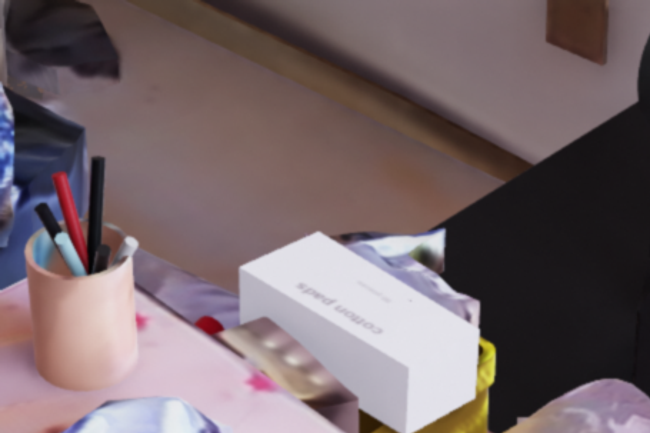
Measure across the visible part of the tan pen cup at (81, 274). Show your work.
Real size: about 7.1 cm
Endpoints: (27, 279), (132, 270)
Size in pixels = sqrt((132 - 27)^2 + (279 - 270)^2) = 105 px
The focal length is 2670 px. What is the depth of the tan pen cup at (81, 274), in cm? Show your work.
Distance from the camera = focal length * real size / size in pixels = 2670 * 7.1 / 105 = 180.5 cm
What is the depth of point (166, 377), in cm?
186.8
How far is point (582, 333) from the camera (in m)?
2.659
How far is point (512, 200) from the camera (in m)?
2.828
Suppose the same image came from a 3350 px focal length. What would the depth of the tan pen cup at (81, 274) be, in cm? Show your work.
Distance from the camera = focal length * real size / size in pixels = 3350 * 7.1 / 105 = 226.5 cm
